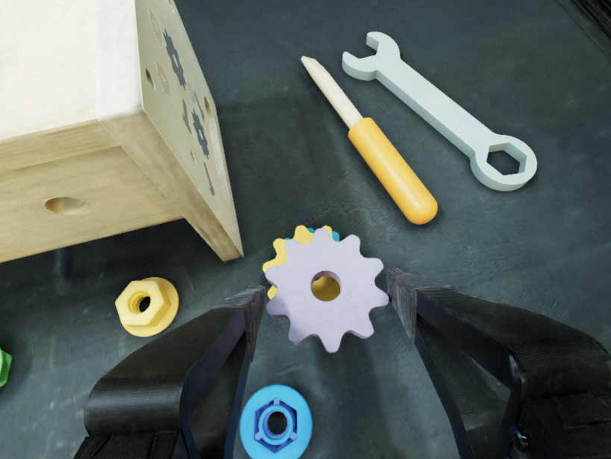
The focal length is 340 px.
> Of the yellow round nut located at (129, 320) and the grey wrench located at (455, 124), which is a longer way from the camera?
That's the grey wrench.
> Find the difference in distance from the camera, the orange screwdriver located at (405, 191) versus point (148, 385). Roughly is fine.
The orange screwdriver located at (405, 191) is farther by 13 cm.
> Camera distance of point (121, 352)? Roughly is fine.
The camera is 19 cm from point (121, 352).
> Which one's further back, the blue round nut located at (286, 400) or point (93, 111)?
That would be the blue round nut located at (286, 400).
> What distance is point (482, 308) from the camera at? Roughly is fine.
Its depth is about 9 cm.
